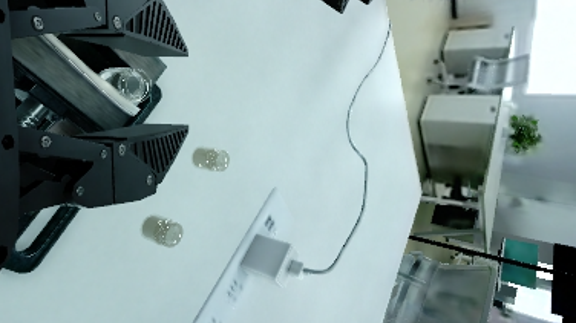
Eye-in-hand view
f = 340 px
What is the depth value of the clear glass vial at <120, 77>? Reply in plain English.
Close to 19.1 centimeters.
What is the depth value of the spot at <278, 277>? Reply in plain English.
Close to 35.5 centimeters.
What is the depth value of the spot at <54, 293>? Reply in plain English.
Close to 23.0 centimeters.
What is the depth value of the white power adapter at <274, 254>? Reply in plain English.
Close to 37.1 centimeters.
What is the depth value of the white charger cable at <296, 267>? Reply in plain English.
Close to 36.2 centimeters.
